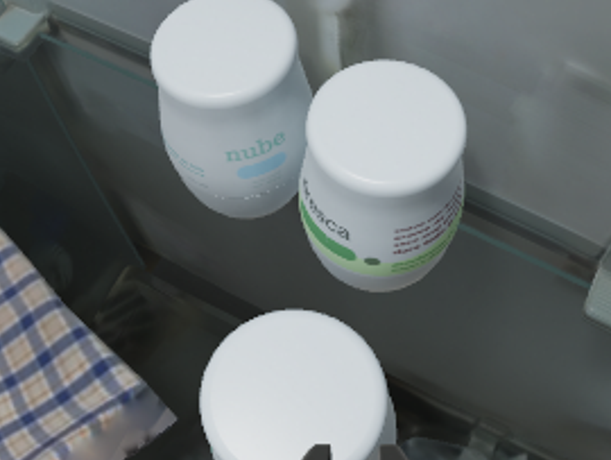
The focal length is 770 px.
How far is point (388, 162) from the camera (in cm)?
20.7
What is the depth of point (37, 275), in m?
0.263
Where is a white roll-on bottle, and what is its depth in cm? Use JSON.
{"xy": [403, 141], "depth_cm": 21.1}
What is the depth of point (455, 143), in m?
0.211
